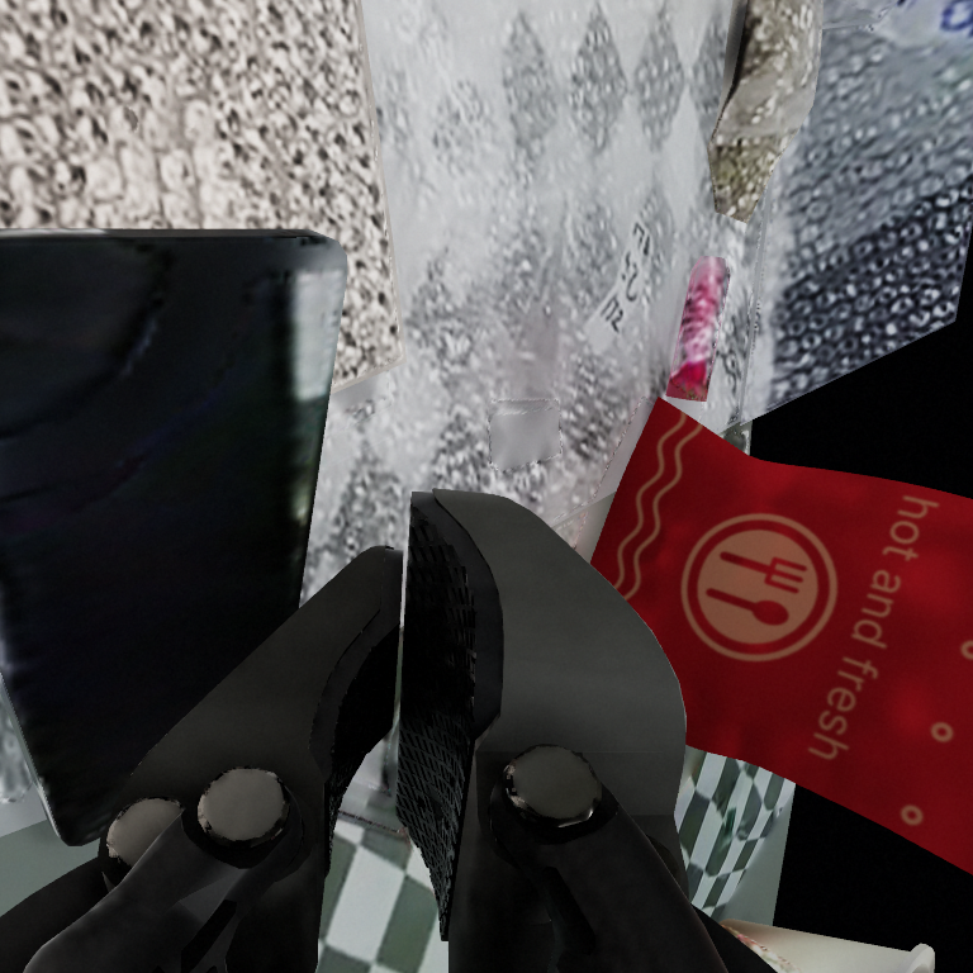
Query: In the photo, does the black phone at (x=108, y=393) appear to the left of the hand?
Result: yep
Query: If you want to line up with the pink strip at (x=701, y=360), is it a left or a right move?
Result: right
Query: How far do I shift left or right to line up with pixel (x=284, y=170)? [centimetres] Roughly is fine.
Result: left by 3
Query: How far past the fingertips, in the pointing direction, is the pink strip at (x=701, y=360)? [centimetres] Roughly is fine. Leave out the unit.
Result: 21
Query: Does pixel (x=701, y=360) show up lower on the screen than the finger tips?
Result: nope
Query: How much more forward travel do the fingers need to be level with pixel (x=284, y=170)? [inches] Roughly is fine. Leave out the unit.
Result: 3
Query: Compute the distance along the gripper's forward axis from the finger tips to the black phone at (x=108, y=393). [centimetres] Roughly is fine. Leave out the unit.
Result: 3
